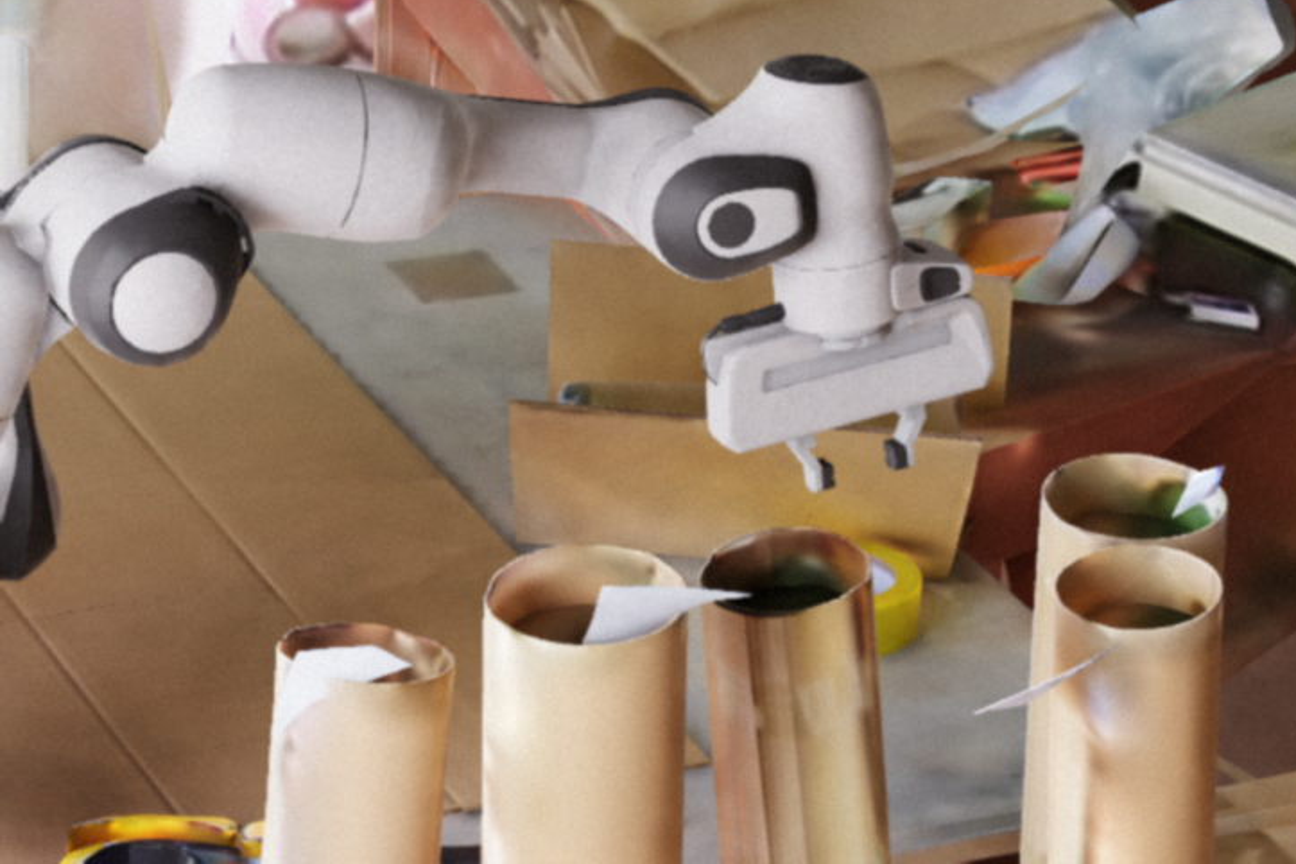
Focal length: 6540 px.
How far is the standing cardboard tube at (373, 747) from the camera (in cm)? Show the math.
Actual size ≈ 11.5 cm
Edge pixels: (270, 740), (446, 753)
Size in the image = √((446 − 270)² + (753 − 740)²) = 176 px
Distance = focal length × actual size ÷ size in the image = 6540 × 11.5 ÷ 176 = 427.3 cm
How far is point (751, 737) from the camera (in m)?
4.427
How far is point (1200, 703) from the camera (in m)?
4.432
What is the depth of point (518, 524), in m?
5.134
